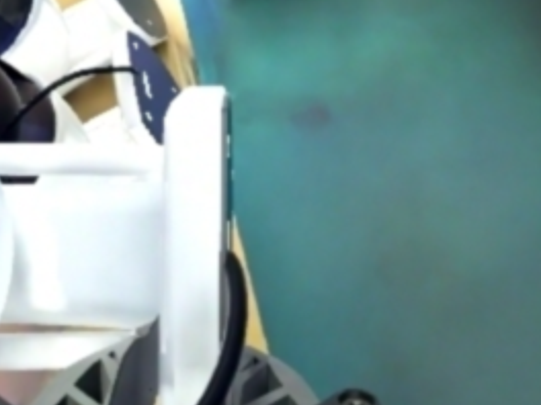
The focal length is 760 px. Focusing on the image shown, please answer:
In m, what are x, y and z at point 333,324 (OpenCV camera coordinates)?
(0.035, 0.068, 0.440)

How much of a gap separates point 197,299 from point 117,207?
0.06 meters

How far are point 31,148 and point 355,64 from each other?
333 mm

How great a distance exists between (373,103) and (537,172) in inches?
4.41

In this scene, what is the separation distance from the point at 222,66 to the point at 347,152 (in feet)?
0.41

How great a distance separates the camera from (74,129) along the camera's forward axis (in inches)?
18.09

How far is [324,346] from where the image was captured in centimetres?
43.6

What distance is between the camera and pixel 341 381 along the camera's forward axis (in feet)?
1.39

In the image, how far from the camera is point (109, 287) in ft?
0.68

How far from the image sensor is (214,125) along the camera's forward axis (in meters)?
0.16

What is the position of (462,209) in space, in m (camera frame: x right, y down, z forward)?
(0.111, 0.003, 0.449)

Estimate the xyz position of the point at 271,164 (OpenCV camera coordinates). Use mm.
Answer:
(1, -25, 499)

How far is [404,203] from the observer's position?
46.1 centimetres

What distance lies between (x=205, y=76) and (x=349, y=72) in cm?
10.7

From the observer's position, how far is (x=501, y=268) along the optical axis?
1.403 feet

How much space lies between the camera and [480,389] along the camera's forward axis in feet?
1.32

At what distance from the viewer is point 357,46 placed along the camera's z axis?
1.717 ft
